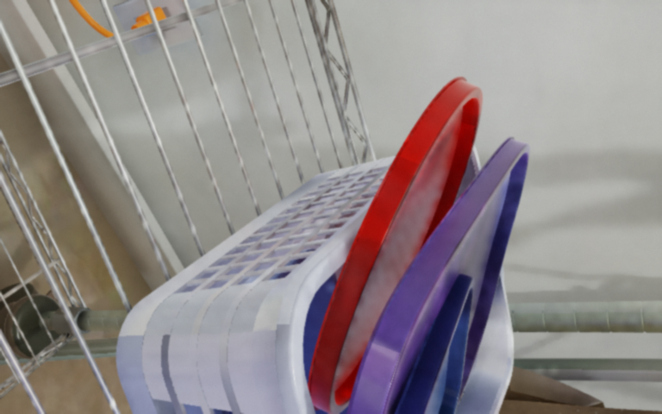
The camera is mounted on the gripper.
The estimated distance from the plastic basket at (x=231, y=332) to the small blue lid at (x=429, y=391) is 9.3 centimetres.
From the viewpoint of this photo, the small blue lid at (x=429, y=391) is 28.5 centimetres away.
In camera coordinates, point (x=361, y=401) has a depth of 22.2 centimetres.
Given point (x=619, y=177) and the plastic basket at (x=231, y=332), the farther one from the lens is point (x=619, y=177).
